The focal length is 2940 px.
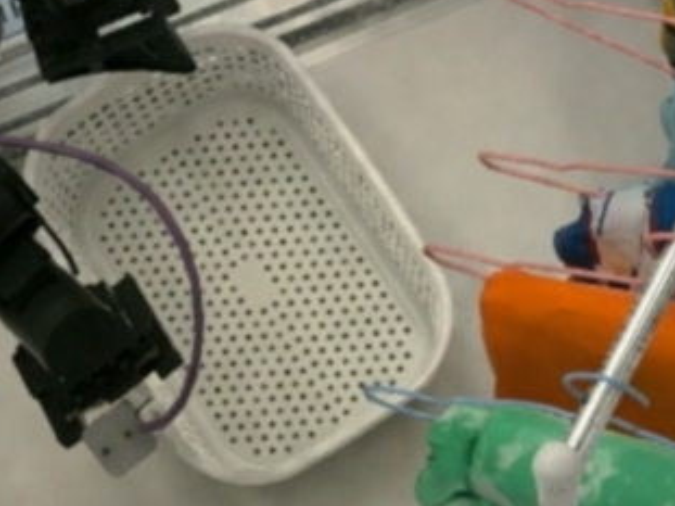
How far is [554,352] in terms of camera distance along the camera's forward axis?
2057mm

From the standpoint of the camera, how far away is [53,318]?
77.26 inches

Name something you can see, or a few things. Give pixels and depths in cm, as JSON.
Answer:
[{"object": "white plastic basket", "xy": [352, 203], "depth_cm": 233.7}]

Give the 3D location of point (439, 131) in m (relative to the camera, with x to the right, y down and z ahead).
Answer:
(0.082, -0.098, 2.361)

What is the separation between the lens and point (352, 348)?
2.310 m

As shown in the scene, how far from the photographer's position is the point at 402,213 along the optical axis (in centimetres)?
224.0

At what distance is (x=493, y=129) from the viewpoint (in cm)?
235.6

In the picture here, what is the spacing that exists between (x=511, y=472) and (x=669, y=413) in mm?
137

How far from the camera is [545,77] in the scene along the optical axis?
236.5 centimetres

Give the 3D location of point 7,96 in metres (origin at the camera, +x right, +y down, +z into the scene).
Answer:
(-0.269, -0.127, 2.423)

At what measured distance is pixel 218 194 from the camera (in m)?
2.363

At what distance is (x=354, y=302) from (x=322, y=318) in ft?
0.093

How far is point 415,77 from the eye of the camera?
7.808ft

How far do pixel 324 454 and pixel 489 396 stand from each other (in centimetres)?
16.2
